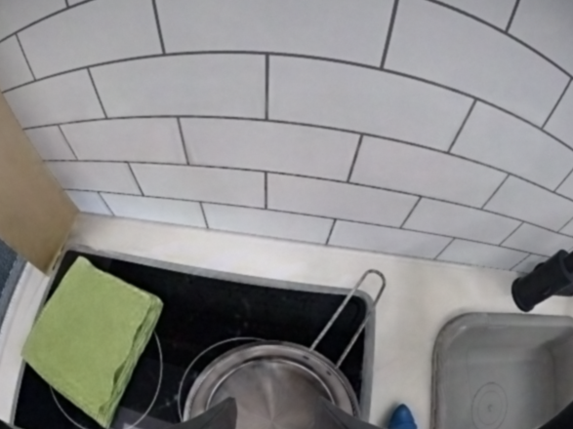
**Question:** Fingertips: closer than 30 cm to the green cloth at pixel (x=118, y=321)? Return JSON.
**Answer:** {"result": true}

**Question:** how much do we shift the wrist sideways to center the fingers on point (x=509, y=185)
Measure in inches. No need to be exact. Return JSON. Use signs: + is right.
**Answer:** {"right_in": 6}

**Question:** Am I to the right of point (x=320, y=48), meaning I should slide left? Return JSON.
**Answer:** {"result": false}

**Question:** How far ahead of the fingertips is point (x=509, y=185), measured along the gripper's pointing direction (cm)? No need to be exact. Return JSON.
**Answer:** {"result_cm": 6}

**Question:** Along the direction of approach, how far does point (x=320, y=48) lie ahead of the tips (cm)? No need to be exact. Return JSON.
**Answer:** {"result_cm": 5}

